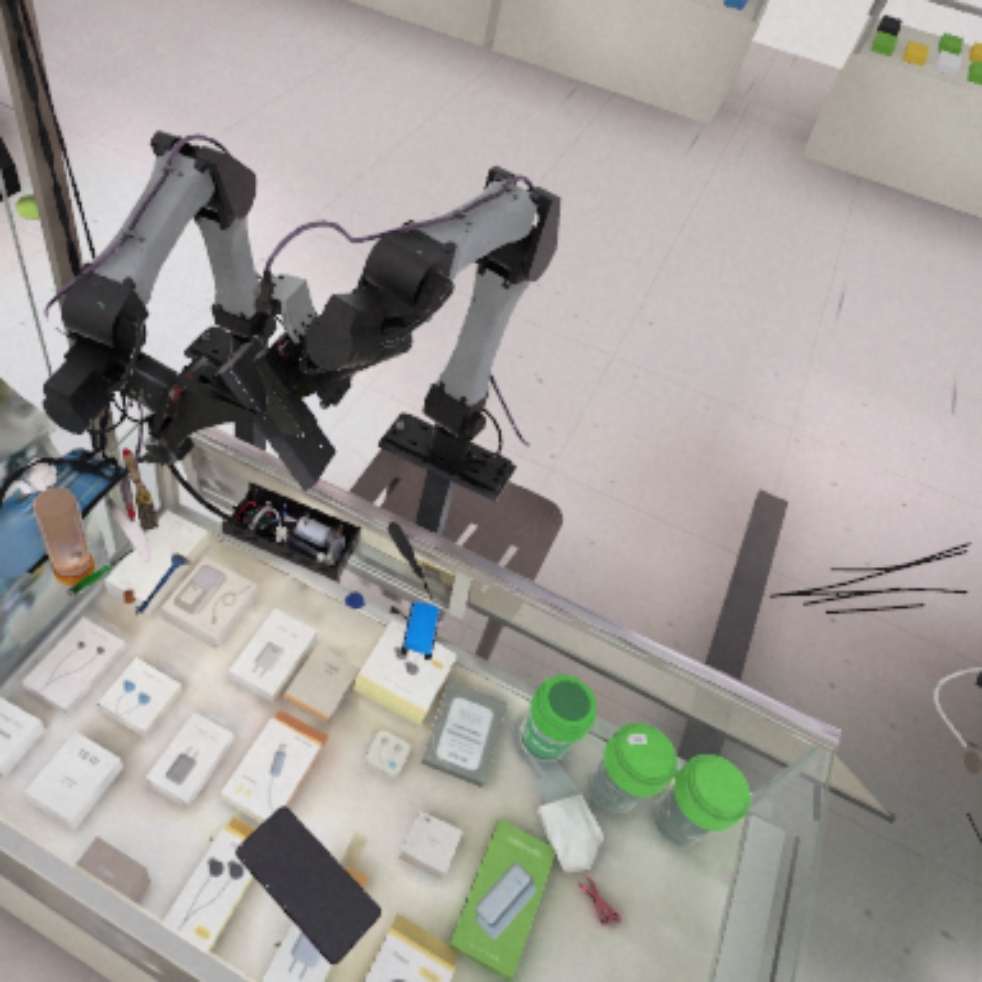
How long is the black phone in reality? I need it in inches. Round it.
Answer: 6 inches
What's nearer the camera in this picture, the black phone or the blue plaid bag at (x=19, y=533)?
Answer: the black phone
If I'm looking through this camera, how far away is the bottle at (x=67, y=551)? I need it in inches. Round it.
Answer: 41 inches
